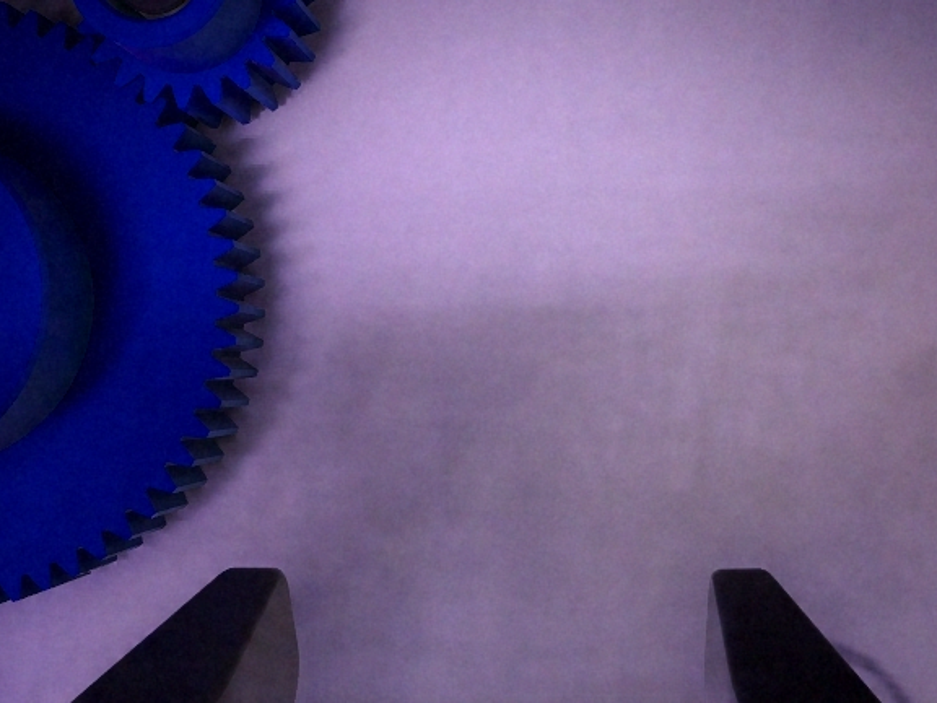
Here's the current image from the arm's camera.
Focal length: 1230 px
Input: Is pixel (x=20, y=495) within a radius of 3 centimeters around the gripper fingertips? Answer yes or no.
Output: No.
Input: gap between jaw tips and pixel (x=376, y=163), in centimeters?
Output: 6.1
Input: tcp to pixel (x=804, y=529) along the approach axis, how far
(in centimeters)
Output: 3.6
Input: If I wanted my jaws lined up with pixel (x=804, y=529), how far would I slide sideways, in centimeters?
Output: 3.0 right
